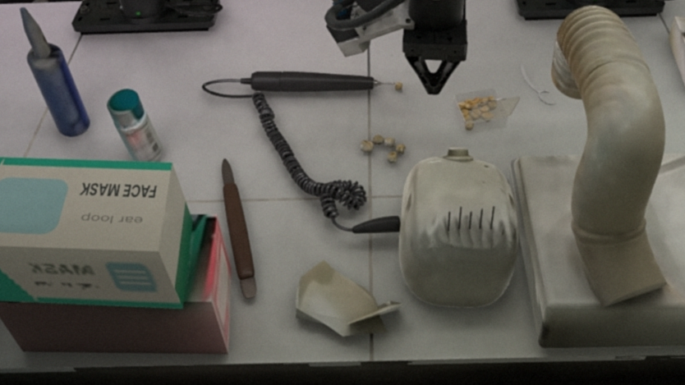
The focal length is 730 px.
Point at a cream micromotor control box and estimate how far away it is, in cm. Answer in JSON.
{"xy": [456, 226], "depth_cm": 65.0}
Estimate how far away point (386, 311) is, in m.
0.679
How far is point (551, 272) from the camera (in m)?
0.631
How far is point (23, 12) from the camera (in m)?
0.780
